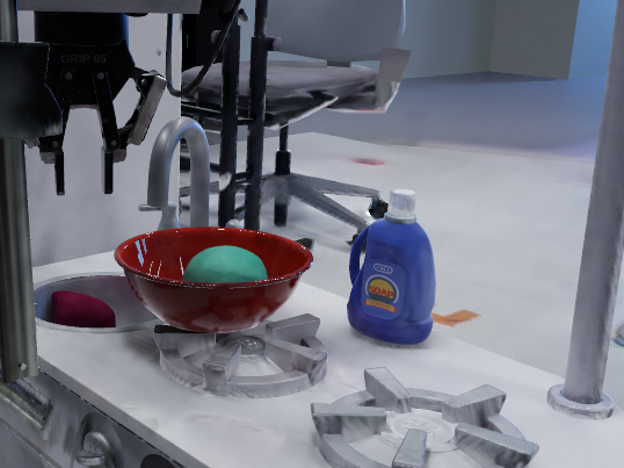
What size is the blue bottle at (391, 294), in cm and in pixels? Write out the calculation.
Actual size ≈ 9.8 cm
Edges: (389, 342), (395, 223)
Size in the image = √((395 − 389)² + (342 − 223)²) = 119 px
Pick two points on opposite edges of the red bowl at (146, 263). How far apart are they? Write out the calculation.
Actual size ≈ 13.2 cm
Edges: (126, 279), (300, 279)
Size in the image = 300 − 126 = 174 px
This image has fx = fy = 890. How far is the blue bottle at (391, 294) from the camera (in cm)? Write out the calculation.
Depth = focal length × actual size ÷ size in the image = 890 × 9.8 ÷ 119 = 73.3 cm
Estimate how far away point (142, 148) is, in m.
0.974
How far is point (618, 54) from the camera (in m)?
0.563
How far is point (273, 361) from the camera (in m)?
0.675
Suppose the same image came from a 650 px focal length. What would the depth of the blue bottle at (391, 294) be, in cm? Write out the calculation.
Depth = focal length × actual size ÷ size in the image = 650 × 9.8 ÷ 119 = 53.5 cm
